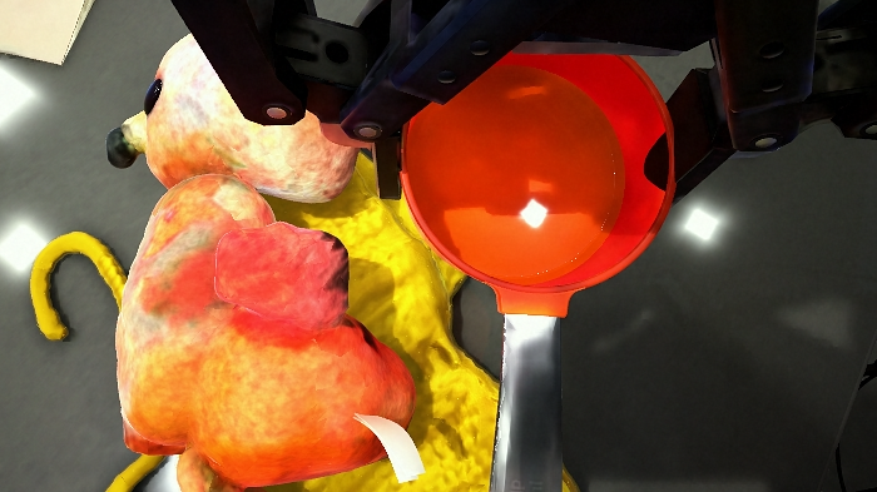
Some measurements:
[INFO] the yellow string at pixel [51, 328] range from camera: 262 mm
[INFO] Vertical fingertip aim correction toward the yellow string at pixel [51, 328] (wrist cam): down
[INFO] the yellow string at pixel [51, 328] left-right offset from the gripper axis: left by 196 mm
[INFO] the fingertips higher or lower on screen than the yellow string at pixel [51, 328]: higher
